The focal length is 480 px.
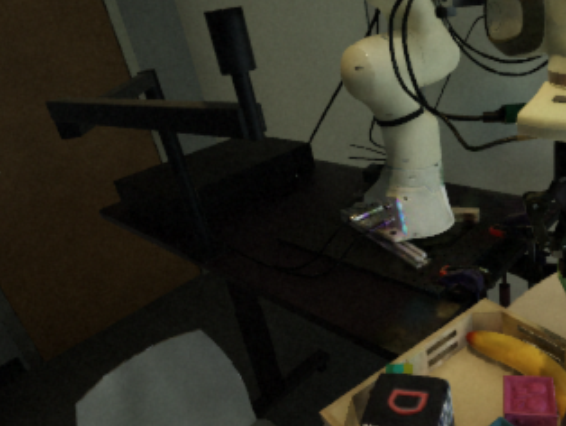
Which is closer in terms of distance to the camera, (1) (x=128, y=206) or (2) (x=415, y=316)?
(2) (x=415, y=316)

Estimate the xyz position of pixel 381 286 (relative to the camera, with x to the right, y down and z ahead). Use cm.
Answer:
(18.8, 13.8, 89.1)

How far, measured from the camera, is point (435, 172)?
0.898 m

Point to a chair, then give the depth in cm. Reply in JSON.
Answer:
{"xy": [177, 416], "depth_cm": 134.8}

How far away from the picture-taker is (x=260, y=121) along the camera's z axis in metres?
0.406

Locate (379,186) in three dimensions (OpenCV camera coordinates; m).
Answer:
(0.202, -0.053, 0.976)

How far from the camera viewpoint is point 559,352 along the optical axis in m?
0.540

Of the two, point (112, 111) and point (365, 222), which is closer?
point (112, 111)

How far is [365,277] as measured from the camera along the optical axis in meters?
0.932

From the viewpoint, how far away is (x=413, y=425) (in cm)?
45.6

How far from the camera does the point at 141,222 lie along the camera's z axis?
1.459m

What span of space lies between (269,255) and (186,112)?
0.686 metres

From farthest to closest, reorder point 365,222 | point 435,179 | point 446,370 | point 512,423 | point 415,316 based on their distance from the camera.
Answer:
point 365,222 → point 435,179 → point 415,316 → point 446,370 → point 512,423

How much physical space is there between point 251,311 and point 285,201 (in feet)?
1.991

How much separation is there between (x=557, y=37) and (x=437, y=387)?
36.5 cm

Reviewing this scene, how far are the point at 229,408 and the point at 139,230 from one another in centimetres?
55.3

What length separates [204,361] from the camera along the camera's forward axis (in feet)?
4.433

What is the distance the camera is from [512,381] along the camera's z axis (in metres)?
0.500
